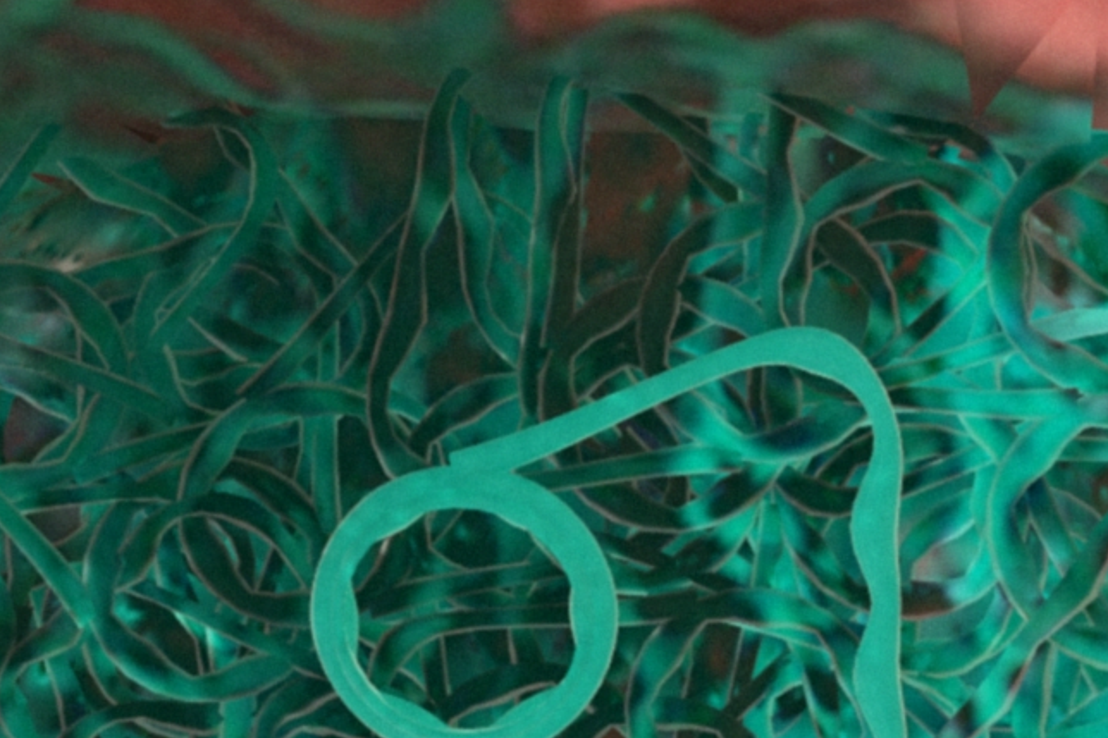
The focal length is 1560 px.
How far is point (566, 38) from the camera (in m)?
0.178
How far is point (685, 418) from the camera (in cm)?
19.2
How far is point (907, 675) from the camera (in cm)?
19.9
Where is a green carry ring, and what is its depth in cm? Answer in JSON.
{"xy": [391, 503], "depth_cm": 16.4}
